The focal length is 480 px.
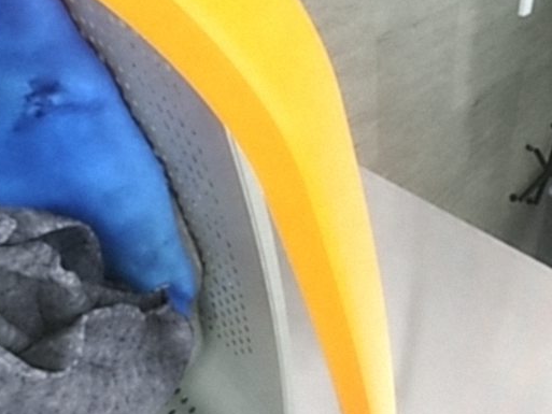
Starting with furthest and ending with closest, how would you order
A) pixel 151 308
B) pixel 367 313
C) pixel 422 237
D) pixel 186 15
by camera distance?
pixel 151 308 > pixel 422 237 > pixel 367 313 > pixel 186 15

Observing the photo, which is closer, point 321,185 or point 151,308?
point 321,185

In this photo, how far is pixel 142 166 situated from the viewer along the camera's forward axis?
0.28 m

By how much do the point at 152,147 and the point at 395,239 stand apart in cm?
15.0

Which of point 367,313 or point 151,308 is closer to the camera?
point 367,313

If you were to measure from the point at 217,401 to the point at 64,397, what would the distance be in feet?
0.44

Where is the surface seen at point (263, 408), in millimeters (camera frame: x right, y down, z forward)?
(-4, 133, 348)

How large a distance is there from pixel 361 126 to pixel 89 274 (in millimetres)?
1533

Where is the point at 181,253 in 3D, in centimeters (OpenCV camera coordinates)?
(-5.1, 2.5, 30.7)

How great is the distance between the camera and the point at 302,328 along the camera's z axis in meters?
0.45

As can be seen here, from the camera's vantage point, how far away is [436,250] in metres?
0.26

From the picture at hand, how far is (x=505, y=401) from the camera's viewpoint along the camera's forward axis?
271 millimetres

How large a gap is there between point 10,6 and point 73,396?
18.8cm

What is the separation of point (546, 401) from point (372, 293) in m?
0.22

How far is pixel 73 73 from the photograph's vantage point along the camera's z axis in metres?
0.25

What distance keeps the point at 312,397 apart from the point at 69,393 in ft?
0.93

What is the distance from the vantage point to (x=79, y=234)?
26.1 cm

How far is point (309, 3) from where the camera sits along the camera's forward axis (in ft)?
4.35

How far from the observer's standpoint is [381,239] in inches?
11.88

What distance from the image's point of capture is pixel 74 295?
241 millimetres

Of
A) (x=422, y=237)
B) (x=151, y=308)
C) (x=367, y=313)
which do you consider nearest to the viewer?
(x=367, y=313)

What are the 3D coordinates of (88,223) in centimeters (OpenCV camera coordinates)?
(-8.9, 0.6, 27.0)
